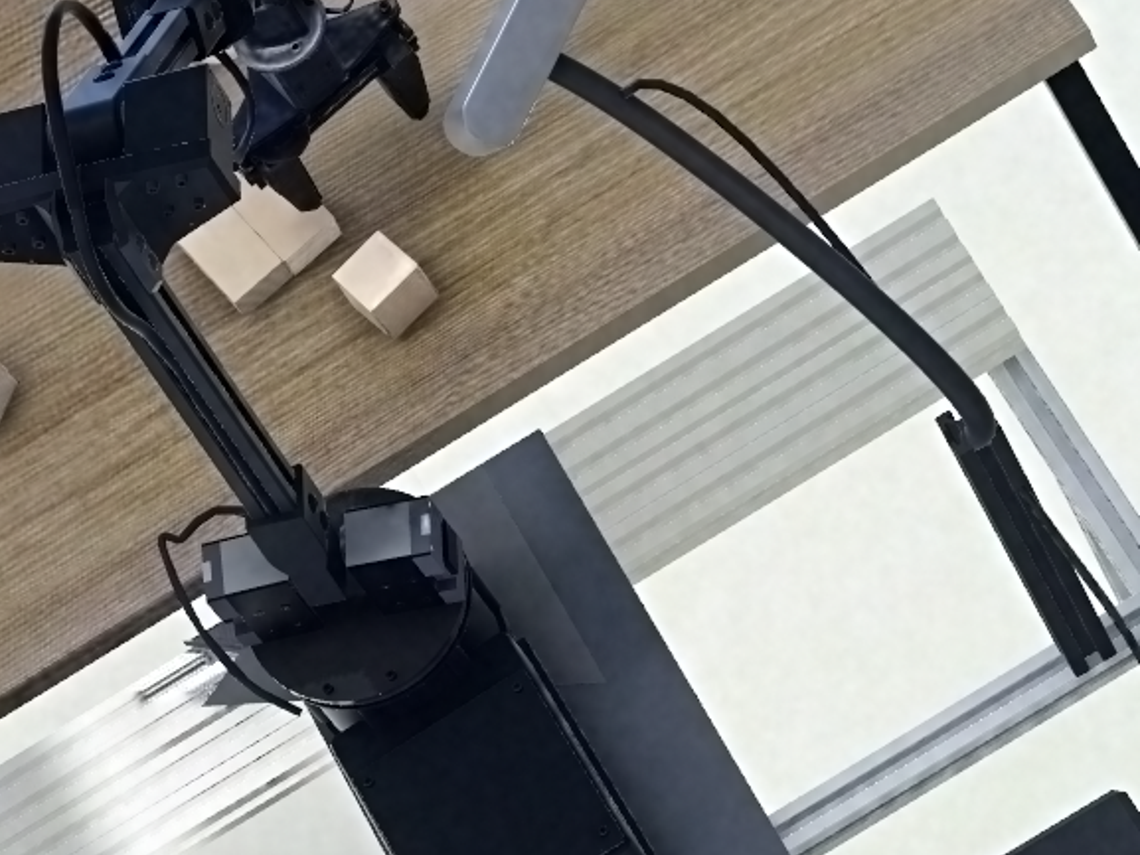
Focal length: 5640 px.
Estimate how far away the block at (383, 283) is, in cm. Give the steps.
Physical span ≈ 4.0 cm
Opposite edges: (353, 253), (416, 316)
Span in pixels = √((416 − 353)² + (316 − 253)²) = 89 px
Distance from the camera = focal length × physical span ÷ span in pixels = 5640 × 4.0 ÷ 89 = 253.5 cm
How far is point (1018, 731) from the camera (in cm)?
235.8
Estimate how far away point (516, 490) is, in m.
2.465
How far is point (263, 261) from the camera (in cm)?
255.6
